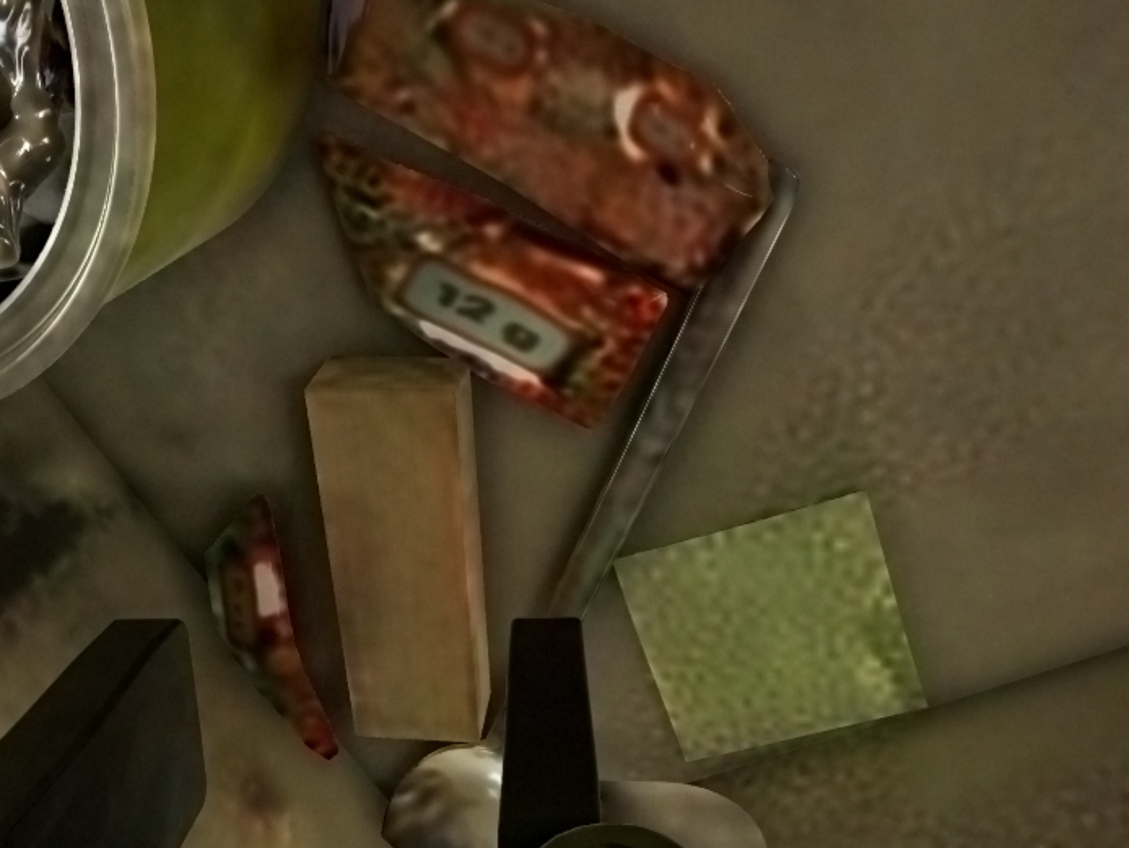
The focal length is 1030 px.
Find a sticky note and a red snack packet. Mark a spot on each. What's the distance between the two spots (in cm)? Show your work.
Sticky note: pixel (713, 625), depth ≈ 19.3 cm
Red snack packet: pixel (571, 75), depth ≈ 14.6 cm
Gap in the image plane ≈ 9.0 cm
Depth gap = 19.3 - 14.6 = 4.7 cm
Distance = √(gap in the image plane² + depth gap²) = √(9.0² + 4.7²) = 10.2 cm
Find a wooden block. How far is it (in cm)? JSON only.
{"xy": [371, 412], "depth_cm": 16.4}
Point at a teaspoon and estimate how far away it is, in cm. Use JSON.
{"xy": [744, 266], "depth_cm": 15.8}
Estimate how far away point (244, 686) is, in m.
0.201
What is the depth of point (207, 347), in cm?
17.8
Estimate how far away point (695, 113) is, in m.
0.148
